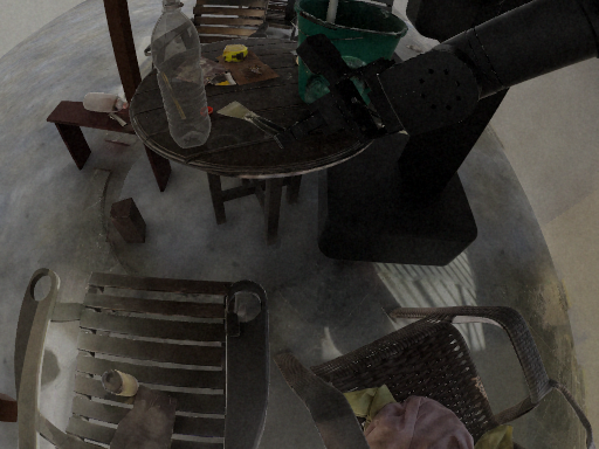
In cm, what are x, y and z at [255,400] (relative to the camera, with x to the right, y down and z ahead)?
(-8.0, 32.0, 46.2)

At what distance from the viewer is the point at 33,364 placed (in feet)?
1.278

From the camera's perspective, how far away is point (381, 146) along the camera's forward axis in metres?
1.186

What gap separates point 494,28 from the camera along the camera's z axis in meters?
0.193

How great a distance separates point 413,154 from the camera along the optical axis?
0.992 meters

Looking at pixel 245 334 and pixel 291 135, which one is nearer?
pixel 291 135

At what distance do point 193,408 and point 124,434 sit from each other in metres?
0.191

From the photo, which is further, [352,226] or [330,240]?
[330,240]

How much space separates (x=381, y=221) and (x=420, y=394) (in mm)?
565

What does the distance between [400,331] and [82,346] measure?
0.906 meters

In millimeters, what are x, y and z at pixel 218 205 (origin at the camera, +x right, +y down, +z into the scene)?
(-325, -77, 1137)

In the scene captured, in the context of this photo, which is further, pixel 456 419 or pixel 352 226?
pixel 352 226

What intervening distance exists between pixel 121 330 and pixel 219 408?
32.1 cm

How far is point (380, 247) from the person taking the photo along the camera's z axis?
1024 mm

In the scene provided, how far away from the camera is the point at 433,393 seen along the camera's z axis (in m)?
0.626

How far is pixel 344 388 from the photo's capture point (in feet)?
1.995

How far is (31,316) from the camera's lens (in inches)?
17.49
